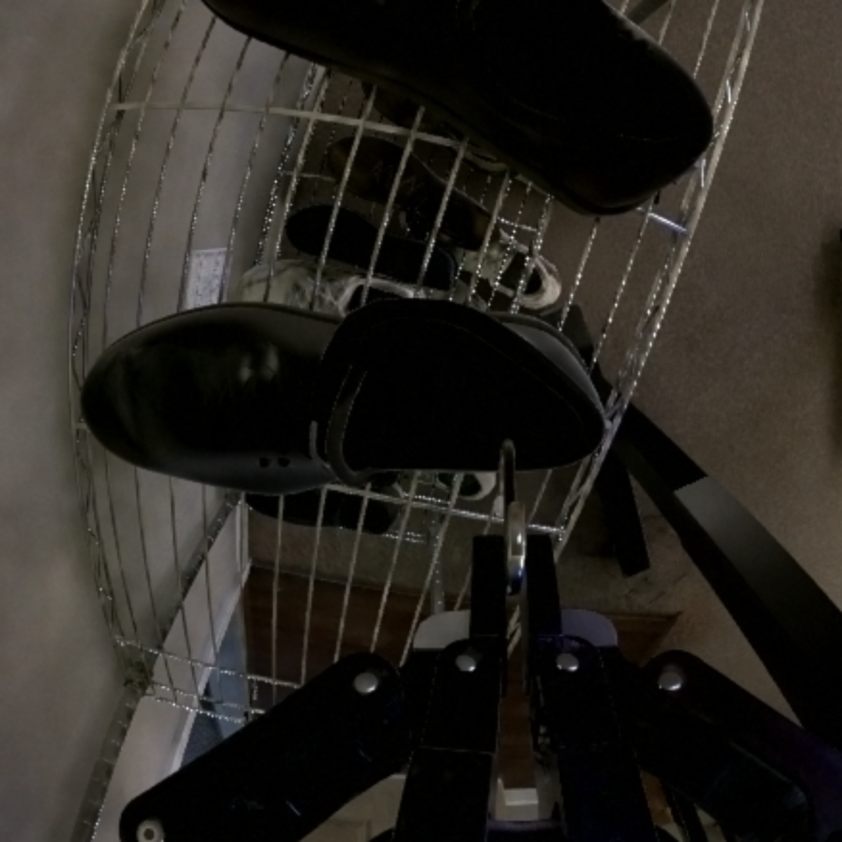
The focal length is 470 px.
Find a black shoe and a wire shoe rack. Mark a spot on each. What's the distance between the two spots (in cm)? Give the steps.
Black shoe: pixel (435, 400), depth: about 26.1 cm
Wire shoe rack: pixel (89, 806), depth: about 24.2 cm
Gap in the image plane: about 49.6 cm
Depth gap = 26.1 - 24.2 = 1.9 cm
Straight-line distance = sqrt(gap in the image plane^2 + depth gap^2) = sqrt(49.6^2 + 1.9^2) = 49.6 cm
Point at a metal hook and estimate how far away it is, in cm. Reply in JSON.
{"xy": [516, 527], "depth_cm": 10.3}
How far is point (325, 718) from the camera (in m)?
0.068
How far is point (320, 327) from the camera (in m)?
0.227
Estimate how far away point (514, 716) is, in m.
1.432
